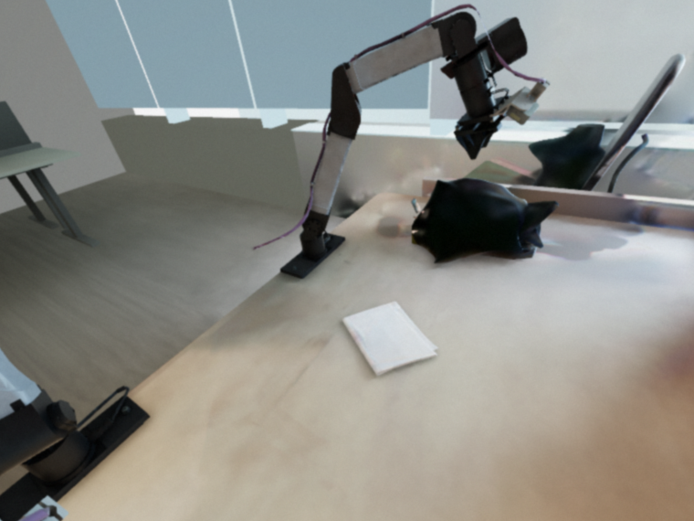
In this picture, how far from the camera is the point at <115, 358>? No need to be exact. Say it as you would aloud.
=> one hundred sixty-six centimetres
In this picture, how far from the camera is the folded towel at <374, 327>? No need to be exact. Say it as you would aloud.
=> sixty-four centimetres
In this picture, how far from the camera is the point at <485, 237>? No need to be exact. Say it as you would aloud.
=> eighty centimetres
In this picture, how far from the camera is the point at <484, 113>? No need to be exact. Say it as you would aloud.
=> sixty-five centimetres
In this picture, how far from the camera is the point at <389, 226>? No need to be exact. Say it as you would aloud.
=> one hundred one centimetres
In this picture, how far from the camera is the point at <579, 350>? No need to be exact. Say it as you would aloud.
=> fifty-six centimetres
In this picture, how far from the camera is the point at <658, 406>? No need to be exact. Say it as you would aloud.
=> forty-seven centimetres
